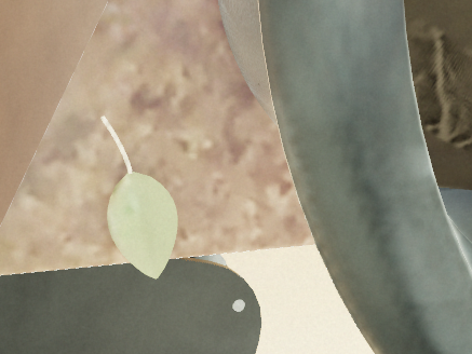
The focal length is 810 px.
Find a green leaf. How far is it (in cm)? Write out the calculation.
Pixel: (132, 216)
Edge pixels: (110, 198), (170, 194)
Size in the image = √((170 − 110)² + (198 − 194)²) = 60 px
Real size ≈ 1.6 cm
Distance = focal length × real size ÷ size in the image = 810 × 1.6 ÷ 60 = 21.6 cm
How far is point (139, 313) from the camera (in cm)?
74.2
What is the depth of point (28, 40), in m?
0.067
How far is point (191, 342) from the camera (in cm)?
76.6
